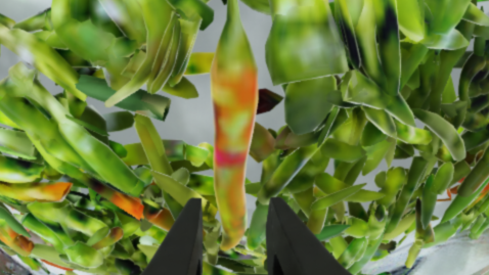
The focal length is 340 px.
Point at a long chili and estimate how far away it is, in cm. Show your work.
Position in the image: (225, 98)
Endpoints: (209, 71), (257, 71)
Span in pixels = 257 - 209 = 48 px
True span: about 1.1 cm
Distance = focal length * true span / span in pixels = 340 * 1.1 / 48 = 7.8 cm
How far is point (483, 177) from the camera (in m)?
0.10
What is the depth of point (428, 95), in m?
0.10
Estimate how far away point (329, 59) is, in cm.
7.5
